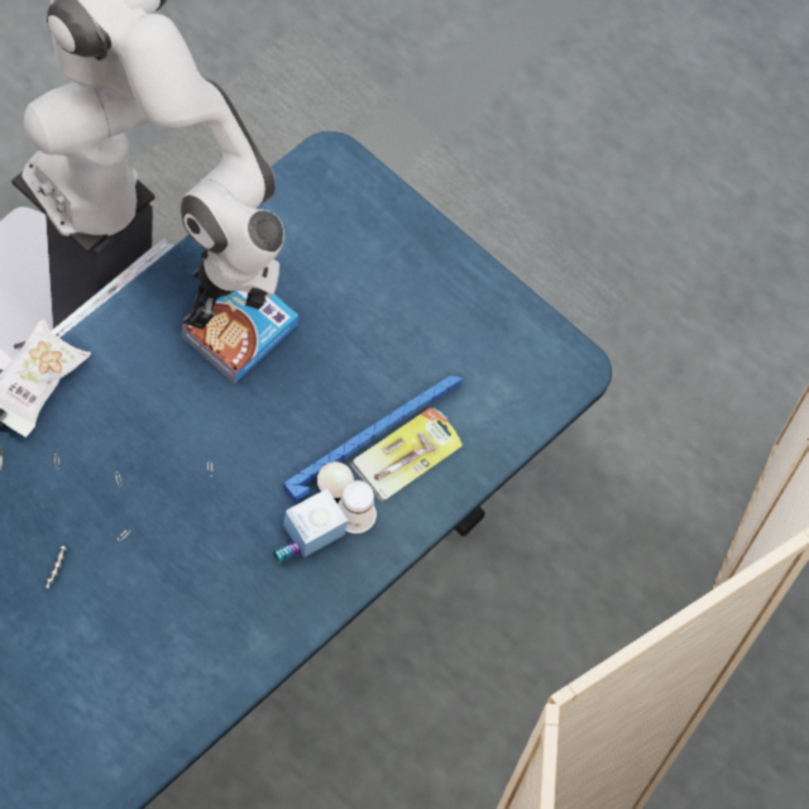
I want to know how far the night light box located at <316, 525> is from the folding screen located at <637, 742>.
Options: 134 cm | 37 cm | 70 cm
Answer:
70 cm
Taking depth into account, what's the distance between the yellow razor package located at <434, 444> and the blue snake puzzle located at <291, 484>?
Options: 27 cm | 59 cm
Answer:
27 cm
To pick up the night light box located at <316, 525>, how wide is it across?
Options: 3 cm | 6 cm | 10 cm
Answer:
10 cm
